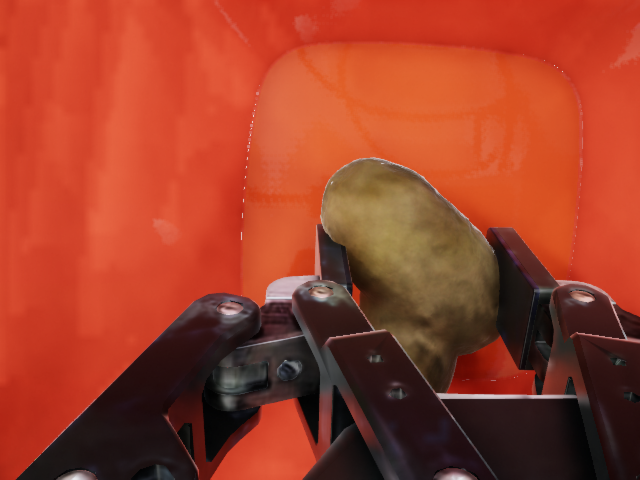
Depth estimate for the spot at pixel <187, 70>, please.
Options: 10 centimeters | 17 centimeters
17 centimeters
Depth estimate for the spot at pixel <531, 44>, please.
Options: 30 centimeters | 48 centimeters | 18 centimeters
18 centimeters
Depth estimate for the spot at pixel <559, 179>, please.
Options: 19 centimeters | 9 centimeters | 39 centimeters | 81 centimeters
19 centimeters
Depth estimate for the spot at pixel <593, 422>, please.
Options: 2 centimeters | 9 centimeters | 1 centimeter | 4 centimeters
9 centimeters
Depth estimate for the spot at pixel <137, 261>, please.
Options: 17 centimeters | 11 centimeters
17 centimeters
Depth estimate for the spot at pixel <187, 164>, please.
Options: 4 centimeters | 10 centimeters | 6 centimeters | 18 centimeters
18 centimeters
